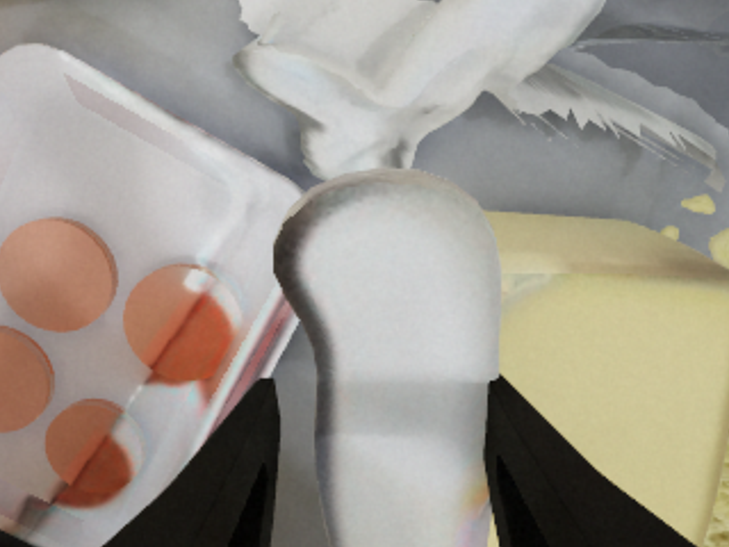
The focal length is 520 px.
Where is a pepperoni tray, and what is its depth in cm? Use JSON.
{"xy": [58, 197], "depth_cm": 20.0}
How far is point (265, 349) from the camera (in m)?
0.209
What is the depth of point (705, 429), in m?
0.138
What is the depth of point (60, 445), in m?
0.215
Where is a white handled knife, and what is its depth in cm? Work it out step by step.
Position in the image: (411, 390)
Edge pixels: (316, 369), (498, 369)
Span in pixels = 498 - 316 = 182 px
Real span: about 3.3 cm
Depth = focal length * real span / span in pixels = 520 * 3.3 / 182 = 9.4 cm
